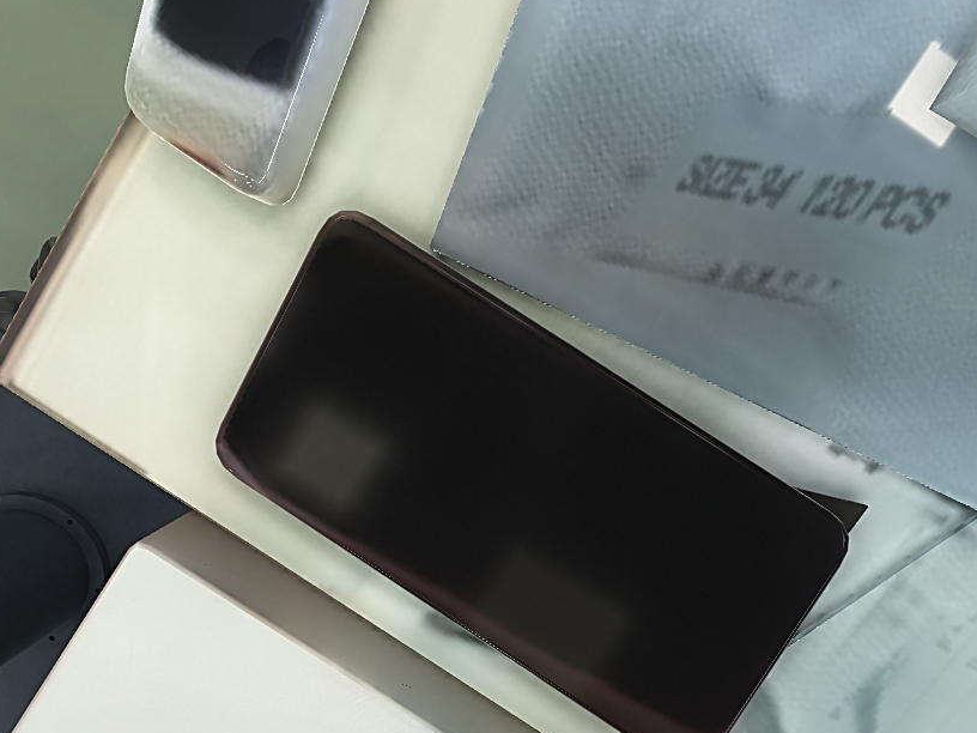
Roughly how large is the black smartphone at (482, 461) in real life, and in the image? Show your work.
True size: about 15.2 cm
Endpoints: (272, 322), (779, 657)
Size in pixels = sqrt((779 - 272)^2 + (657 - 322)^2) = 608 px
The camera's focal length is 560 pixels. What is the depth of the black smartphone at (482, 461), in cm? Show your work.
Distance = focal length * true size / size in pixels = 560 * 15.2 / 608 = 14.0 cm
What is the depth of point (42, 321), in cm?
14.6
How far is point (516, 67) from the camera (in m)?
0.133
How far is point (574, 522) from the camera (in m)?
0.140
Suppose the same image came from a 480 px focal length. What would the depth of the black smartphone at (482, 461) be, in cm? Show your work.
Distance = focal length * true size / size in pixels = 480 * 15.2 / 608 = 12.0 cm
